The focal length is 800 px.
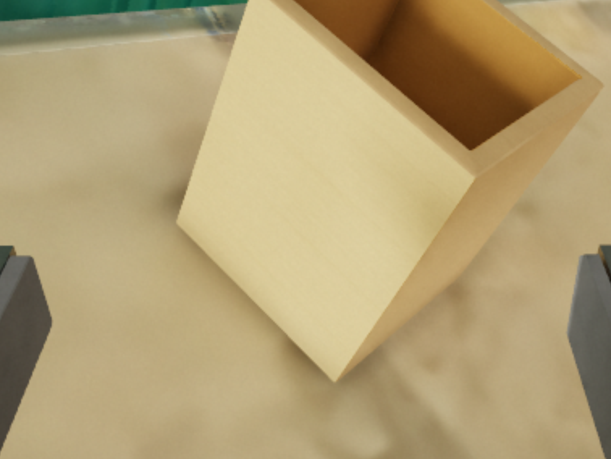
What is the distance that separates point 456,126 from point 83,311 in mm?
138

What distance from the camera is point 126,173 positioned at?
0.290 metres

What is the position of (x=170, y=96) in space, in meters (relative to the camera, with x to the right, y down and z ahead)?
(-0.054, -0.054, 0.325)

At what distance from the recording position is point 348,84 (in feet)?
0.671

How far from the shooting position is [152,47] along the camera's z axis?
341 millimetres

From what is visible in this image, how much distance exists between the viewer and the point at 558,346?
305 mm

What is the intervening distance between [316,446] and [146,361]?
5.8cm

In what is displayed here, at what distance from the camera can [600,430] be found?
0.107 meters

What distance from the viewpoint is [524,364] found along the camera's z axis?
29.3cm

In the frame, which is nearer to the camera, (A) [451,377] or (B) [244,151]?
(B) [244,151]

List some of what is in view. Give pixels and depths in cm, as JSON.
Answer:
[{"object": "wooden holder box", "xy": [333, 241], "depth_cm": 23.2}]

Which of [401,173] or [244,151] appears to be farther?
[244,151]

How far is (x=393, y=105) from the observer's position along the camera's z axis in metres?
0.198

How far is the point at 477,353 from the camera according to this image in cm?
28.9

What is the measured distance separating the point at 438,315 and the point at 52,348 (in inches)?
5.36

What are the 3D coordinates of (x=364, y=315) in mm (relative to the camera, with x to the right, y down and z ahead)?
(18, 26, 237)

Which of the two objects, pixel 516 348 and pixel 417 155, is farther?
pixel 516 348

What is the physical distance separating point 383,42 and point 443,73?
26 mm
